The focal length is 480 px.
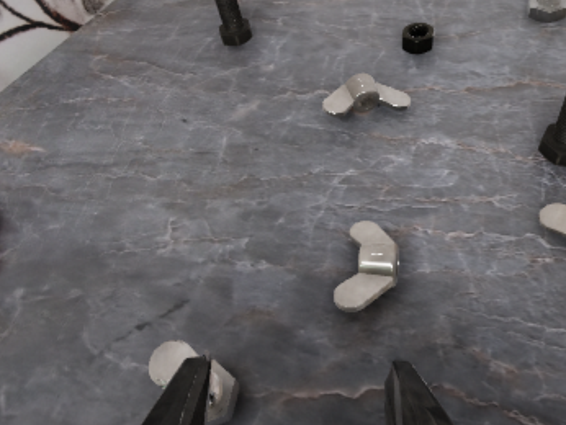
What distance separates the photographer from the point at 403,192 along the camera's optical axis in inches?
10.11

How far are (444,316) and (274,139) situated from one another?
147 mm

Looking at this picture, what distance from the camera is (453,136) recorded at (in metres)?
0.272

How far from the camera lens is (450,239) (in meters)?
0.235

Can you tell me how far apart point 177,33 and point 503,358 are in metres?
0.337

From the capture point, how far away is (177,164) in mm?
303

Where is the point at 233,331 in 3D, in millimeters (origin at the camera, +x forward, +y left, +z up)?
(231, 23, -54)

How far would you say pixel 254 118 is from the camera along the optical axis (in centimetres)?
31.4

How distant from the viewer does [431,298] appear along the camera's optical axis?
22.0 cm

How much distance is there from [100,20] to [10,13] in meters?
0.074

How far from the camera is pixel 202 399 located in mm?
88

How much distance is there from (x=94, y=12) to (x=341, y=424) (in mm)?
458

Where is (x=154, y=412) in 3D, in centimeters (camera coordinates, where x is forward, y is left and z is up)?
(8.5, 2.1, -3.3)

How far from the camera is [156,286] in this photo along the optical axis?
0.254 meters

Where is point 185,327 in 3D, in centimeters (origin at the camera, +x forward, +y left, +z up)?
(23.7, 4.6, -5.4)

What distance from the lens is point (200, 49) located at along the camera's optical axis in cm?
37.3
